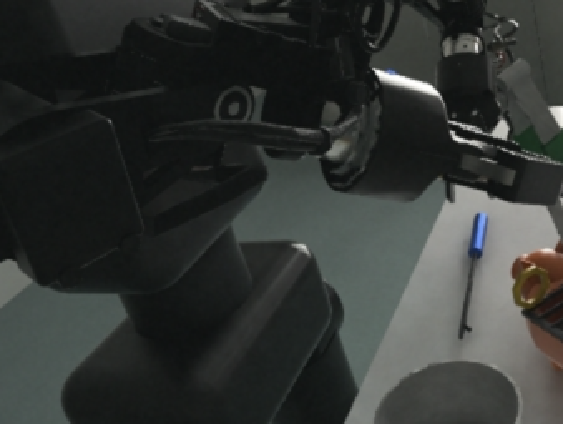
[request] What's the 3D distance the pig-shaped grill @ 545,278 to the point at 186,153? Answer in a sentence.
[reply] Measured point to point, the pig-shaped grill @ 545,278 and the point at 186,153 are 36.5 centimeters apart.
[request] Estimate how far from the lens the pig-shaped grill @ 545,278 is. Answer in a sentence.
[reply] The camera depth at the pig-shaped grill @ 545,278 is 56.9 centimeters.
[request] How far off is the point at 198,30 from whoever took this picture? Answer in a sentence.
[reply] The depth of the point at 198,30 is 33.4 centimeters.
